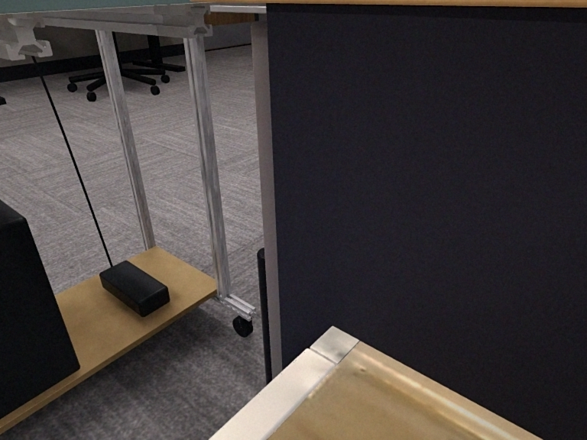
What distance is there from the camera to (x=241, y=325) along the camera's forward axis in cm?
79.5

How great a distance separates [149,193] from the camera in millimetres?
1395

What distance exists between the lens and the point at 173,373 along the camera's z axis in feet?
2.450

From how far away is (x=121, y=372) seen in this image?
0.750 meters

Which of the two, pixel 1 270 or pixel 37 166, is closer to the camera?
pixel 1 270

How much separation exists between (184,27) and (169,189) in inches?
47.15

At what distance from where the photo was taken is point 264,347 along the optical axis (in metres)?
0.241

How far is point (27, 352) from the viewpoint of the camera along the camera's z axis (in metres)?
0.571

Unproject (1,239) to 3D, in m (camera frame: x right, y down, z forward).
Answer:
(-0.344, 0.023, 0.504)

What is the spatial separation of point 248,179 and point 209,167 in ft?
2.657

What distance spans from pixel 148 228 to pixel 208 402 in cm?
40.5

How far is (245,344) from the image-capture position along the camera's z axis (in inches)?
31.65

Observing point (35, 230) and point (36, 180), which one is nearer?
point (35, 230)

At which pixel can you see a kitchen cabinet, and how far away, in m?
(273, 408), 0.127 m

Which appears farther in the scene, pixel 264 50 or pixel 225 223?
pixel 225 223

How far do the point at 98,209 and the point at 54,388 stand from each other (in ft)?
2.556

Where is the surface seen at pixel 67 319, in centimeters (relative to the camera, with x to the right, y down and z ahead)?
(-39.3, 17.3, 74.3)

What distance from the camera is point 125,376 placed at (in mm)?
741
